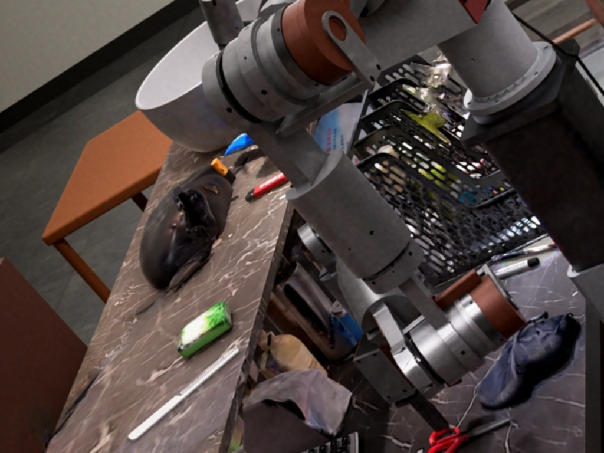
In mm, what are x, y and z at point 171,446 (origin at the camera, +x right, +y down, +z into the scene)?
(-165, 277, 2142)

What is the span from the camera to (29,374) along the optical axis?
2430 mm

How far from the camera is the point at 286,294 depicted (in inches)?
107.32

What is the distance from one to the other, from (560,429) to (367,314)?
0.374 metres

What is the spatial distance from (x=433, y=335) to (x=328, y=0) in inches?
16.09

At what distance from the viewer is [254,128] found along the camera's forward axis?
1823mm

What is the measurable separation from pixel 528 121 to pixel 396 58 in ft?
0.662

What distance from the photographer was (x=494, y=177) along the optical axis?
2.722 metres

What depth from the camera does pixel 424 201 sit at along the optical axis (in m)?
2.677

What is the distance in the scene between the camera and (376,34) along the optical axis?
204.8 centimetres

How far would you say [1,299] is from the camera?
2.457 meters

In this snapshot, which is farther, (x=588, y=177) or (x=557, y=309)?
(x=557, y=309)

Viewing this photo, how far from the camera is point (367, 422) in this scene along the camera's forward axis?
257.1 centimetres

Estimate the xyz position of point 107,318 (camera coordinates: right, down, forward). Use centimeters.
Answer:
(-30.1, 14.3, 262.6)

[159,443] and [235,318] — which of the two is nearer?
[159,443]

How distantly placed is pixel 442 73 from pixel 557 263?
0.478 metres

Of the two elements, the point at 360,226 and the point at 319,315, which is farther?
the point at 319,315
